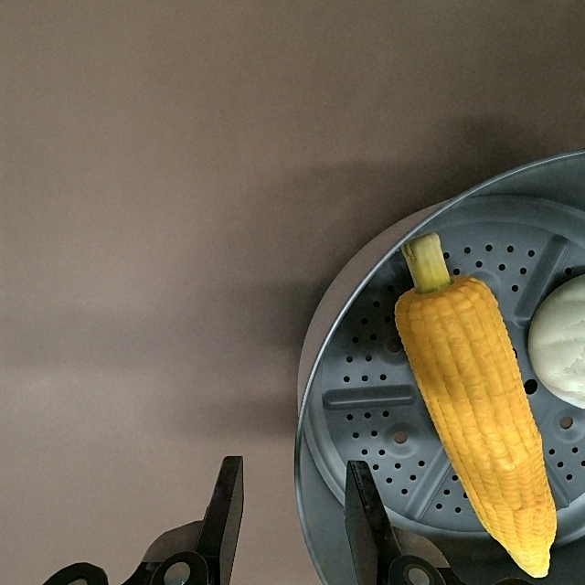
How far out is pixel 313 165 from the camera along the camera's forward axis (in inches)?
7.47

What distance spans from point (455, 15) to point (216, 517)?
0.267 m

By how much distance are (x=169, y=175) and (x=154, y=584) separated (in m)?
0.189

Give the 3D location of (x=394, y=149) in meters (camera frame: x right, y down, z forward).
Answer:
(0.062, -0.087, 0.188)

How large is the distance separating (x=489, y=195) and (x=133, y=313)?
8.97 inches

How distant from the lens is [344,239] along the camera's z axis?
0.638ft

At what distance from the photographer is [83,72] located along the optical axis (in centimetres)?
18.5

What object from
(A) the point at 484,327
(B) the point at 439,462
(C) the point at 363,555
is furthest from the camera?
(B) the point at 439,462

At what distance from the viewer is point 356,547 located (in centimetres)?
9.4

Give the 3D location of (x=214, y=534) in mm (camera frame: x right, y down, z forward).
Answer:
(-20, 61, 78)

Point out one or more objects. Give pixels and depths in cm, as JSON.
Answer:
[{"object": "yellow corn", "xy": [464, 376], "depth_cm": 14.6}]

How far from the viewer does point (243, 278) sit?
0.648 ft

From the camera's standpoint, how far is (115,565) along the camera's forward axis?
221 millimetres

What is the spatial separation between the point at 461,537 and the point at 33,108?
0.389m

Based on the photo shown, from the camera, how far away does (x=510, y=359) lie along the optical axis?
149mm

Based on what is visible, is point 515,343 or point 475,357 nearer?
point 475,357

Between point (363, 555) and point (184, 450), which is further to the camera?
point (184, 450)

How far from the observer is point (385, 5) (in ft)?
0.590
